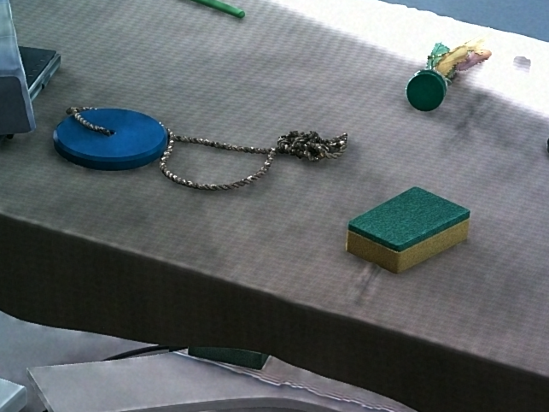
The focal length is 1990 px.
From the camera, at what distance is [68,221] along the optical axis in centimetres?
172.2

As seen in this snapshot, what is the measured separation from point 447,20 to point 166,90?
357 millimetres

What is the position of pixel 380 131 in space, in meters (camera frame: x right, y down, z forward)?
(0.101, -0.071, 1.904)

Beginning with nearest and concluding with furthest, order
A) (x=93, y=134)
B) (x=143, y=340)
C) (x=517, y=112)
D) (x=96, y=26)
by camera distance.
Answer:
(x=143, y=340) → (x=93, y=134) → (x=517, y=112) → (x=96, y=26)

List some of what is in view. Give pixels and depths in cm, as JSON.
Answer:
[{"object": "knotted rope", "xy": [302, 145], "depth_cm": 183.7}, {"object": "twisted rope cord", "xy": [207, 143], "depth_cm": 185.5}, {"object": "scouring sponge", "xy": [420, 230], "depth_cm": 168.3}]

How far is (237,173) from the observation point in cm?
181.5

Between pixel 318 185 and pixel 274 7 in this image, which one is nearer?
pixel 318 185

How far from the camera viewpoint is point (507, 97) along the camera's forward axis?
198.4 centimetres

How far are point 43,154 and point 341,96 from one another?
31.7 centimetres

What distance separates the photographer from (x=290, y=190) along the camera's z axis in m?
1.79

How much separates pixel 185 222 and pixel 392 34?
466 mm

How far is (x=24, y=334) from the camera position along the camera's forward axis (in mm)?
2787

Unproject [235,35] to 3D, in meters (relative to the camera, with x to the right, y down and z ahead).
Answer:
(-0.041, -0.178, 2.081)

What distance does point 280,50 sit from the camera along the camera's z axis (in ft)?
6.74

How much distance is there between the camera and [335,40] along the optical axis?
81.99 inches

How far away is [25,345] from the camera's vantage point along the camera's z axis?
2.76 meters

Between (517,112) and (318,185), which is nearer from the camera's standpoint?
(318,185)

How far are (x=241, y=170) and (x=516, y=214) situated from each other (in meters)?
0.25
